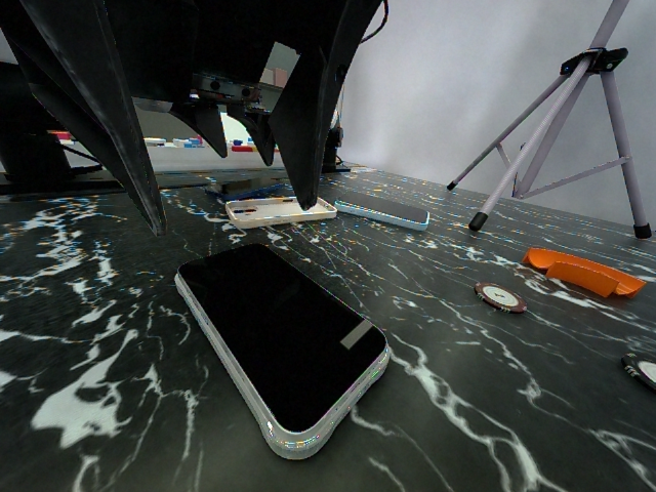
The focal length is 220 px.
Operator: The clear phone case @ column 290, row 453 and the blue phone case @ column 415, row 224: distance? I need it in metres.
Robot: roughly 0.301 meters
Operator: Quick one: depth of the clear phone case @ column 290, row 453? I need it in metres.
Robot: roughly 0.084 meters
Operator: How far back from the lens is the cream phone case @ column 276, row 207? I need it in metres.
Robot: roughly 0.341 meters
Operator: What depth would a depth sensor at the camera report for the blue phone case @ column 415, row 224? I need it in metres.
Robot: roughly 0.325 meters
